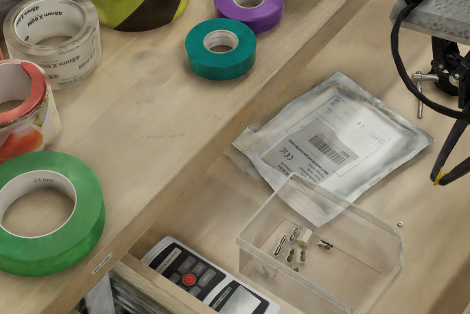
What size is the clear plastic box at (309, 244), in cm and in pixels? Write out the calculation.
Actual size ≈ 14.9 cm
Edges: (257, 210), (384, 294)
Size in the image = √((384 - 257)² + (294 - 210)²) = 152 px
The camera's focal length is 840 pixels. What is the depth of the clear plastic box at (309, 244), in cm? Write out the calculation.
Depth = focal length · actual size / size in the image = 840 · 14.9 / 152 = 82.3 cm
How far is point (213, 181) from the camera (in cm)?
95.7
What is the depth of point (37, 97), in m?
0.768
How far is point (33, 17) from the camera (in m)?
0.872
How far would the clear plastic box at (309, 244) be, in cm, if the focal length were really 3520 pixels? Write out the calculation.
Depth = focal length · actual size / size in the image = 3520 · 14.9 / 152 = 345.1 cm
